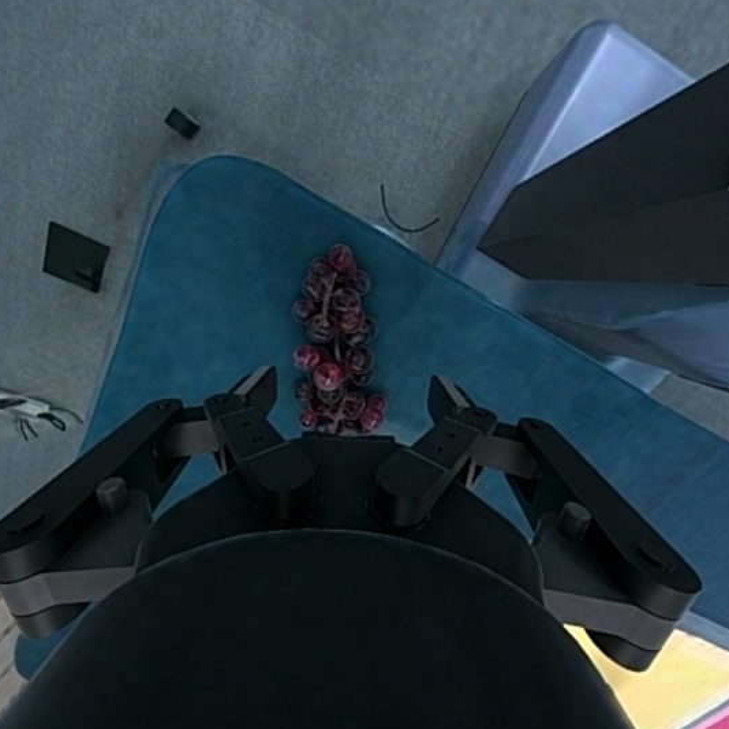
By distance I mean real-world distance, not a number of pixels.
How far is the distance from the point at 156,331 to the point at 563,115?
802 mm

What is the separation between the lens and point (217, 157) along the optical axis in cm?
17.7

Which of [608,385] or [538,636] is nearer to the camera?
[538,636]

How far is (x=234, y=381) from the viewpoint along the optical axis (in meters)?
0.230

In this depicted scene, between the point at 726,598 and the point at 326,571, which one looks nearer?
the point at 326,571

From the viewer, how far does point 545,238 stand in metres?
0.395

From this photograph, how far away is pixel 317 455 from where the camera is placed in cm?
7.9

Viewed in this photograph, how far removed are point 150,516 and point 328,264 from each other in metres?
0.166

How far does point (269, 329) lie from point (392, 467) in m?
0.183

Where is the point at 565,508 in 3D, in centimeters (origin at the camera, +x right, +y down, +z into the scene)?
(4.7, 3.4, 6.8)

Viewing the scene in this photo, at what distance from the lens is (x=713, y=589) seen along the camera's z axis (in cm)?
32.3

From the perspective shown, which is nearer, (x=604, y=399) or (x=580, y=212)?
(x=604, y=399)

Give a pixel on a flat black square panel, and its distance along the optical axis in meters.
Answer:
[67, 264], 0.848 meters

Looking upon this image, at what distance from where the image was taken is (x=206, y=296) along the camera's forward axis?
0.207 metres

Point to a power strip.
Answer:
[26, 404]

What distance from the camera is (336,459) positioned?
78 millimetres

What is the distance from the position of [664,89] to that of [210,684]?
0.956 metres

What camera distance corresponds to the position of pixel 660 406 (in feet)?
0.814

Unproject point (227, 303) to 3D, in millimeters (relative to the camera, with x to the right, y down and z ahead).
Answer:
(-112, -50, 209)
